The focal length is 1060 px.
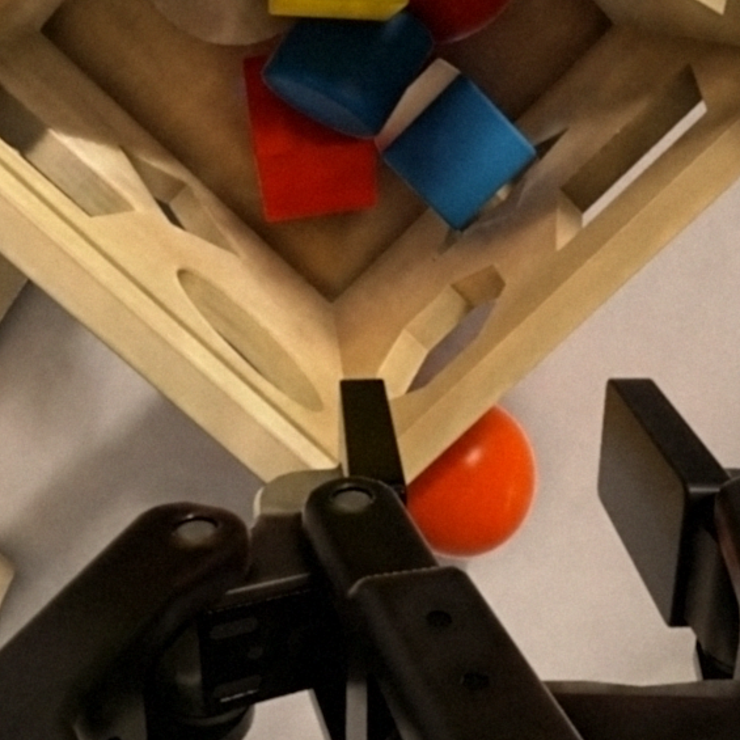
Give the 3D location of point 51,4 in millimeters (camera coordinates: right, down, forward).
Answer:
(-88, -101, 285)

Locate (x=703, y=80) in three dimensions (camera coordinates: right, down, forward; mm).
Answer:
(73, -63, 233)

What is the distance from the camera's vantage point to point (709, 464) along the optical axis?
14.2cm

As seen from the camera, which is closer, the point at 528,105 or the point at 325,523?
the point at 325,523

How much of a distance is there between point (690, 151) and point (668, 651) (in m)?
0.256

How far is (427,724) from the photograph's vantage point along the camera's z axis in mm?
85

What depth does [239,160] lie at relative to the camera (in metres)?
0.320

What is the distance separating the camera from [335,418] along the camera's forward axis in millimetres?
247

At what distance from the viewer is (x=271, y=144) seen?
0.275m

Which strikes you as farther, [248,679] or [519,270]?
[519,270]

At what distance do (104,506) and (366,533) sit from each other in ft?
0.913

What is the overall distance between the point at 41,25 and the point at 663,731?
10.66 inches

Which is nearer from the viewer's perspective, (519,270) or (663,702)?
(663,702)

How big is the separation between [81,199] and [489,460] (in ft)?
0.495

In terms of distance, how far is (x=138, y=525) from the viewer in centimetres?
11.9

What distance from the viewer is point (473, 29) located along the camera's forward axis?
0.278 meters

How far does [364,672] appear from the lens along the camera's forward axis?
0.102m
